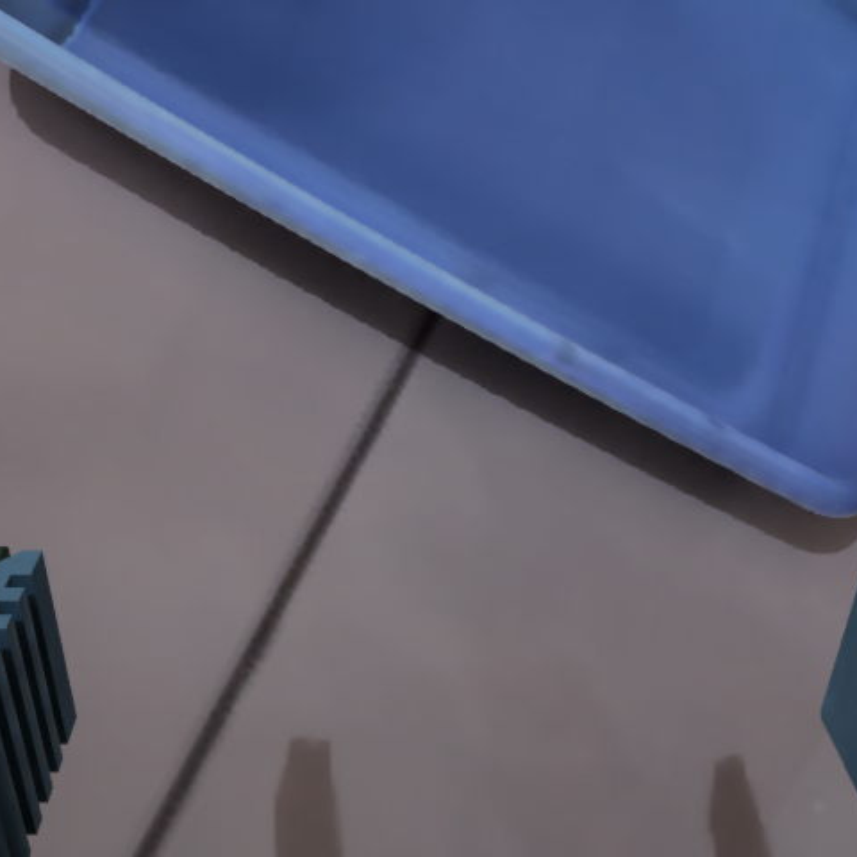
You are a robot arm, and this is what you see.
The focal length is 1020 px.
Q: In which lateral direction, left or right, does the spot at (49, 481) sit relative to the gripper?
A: Left.
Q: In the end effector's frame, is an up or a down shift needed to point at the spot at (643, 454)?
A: Down.
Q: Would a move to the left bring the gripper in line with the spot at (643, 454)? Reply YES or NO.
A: NO.
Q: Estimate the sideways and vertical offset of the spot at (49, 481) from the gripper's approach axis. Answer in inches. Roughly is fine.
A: Left by 3 in, then down by 2 in.
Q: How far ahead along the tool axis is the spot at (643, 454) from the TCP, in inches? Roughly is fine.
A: About 6 in.
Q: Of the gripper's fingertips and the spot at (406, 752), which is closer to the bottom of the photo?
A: The spot at (406, 752).
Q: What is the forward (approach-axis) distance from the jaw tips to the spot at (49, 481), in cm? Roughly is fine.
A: About 11 cm.
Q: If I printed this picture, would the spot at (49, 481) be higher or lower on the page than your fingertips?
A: Higher.
